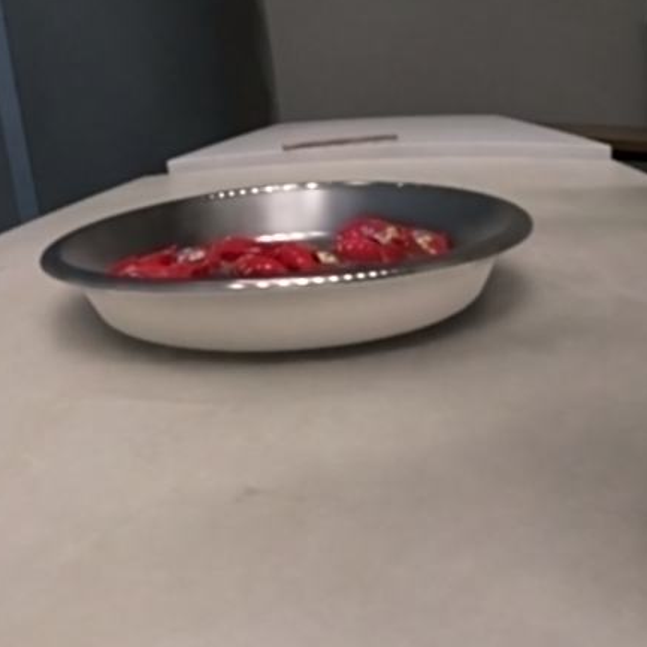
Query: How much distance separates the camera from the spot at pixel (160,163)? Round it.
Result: About 176 centimeters.
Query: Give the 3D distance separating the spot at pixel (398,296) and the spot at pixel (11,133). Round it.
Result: About 106 centimeters.
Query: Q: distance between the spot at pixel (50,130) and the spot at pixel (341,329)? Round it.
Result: About 116 centimeters.
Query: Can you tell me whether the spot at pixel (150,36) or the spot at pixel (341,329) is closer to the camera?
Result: The spot at pixel (341,329).
